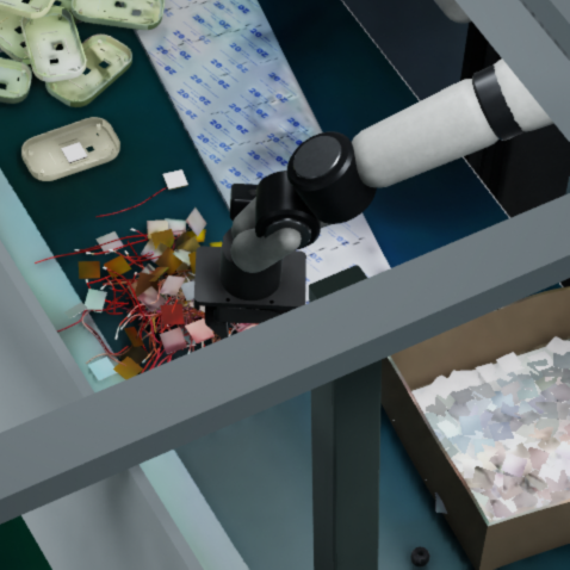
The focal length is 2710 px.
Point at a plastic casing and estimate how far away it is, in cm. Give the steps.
Location: (61, 29)
Edges: (27, 52), (79, 37)
Size in the image = sqrt((79 - 27)^2 + (52 - 37)^2) = 54 px
Physical size: about 6.0 cm
Depth = focal length * physical size / size in the image = 2710 * 6.0 / 54 = 301.1 cm
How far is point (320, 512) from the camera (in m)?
2.02
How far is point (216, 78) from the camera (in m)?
2.83
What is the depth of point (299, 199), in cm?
238.9
